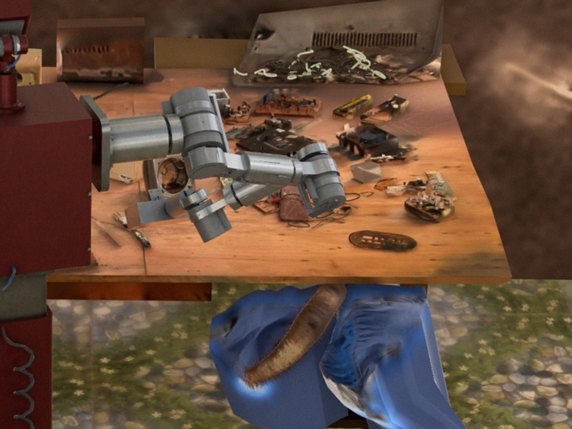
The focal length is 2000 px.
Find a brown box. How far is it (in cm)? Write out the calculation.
Position in the image: (87, 50)
Edge pixels: (57, 49), (144, 50)
Span in pixels = sqrt((144 - 57)^2 + (50 - 49)^2) = 87 px
True span: about 21.6 cm
Depth = focal length * true span / span in pixels = 2000 * 21.6 / 87 = 496.6 cm
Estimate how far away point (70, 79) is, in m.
5.014
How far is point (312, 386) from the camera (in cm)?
418.1
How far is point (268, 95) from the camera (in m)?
4.942
